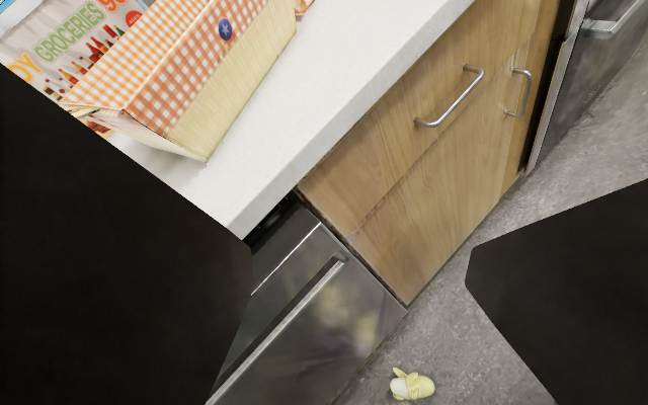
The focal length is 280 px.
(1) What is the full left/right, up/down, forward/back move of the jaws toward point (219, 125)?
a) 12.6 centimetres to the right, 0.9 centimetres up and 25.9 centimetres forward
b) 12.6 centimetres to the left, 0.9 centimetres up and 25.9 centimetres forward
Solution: b)
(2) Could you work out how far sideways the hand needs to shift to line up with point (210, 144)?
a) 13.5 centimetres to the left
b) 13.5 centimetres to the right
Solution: a)
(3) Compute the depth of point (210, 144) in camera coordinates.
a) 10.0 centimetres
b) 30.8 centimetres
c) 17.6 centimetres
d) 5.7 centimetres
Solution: b)
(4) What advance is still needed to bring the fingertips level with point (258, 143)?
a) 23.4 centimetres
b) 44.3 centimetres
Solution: a)
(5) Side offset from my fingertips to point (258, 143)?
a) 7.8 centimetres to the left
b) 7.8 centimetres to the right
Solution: a)
